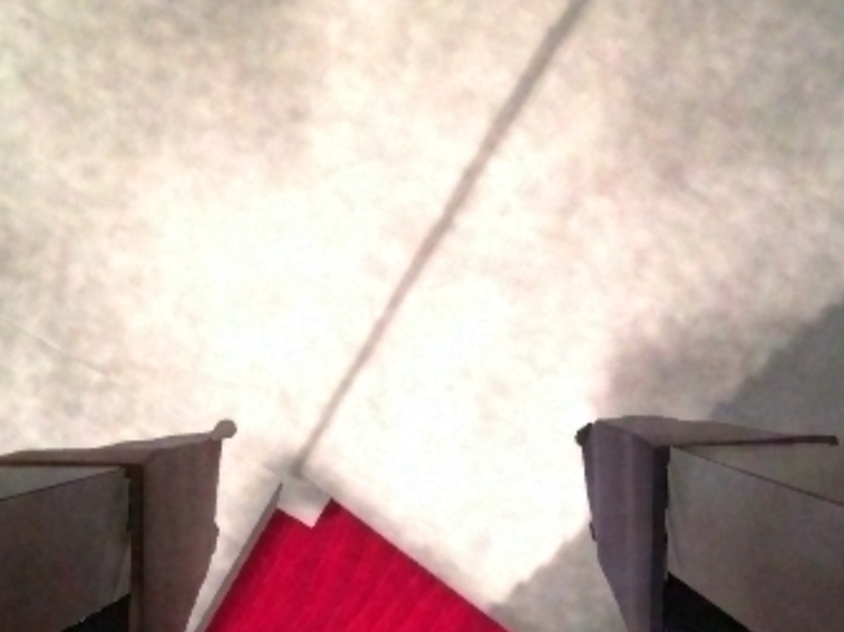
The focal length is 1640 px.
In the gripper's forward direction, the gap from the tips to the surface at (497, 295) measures 4.5 centimeters.
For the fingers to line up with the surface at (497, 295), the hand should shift 1.0 centimeters to the right.
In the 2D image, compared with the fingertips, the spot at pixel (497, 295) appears higher.
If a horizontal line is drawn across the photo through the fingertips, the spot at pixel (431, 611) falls below it.
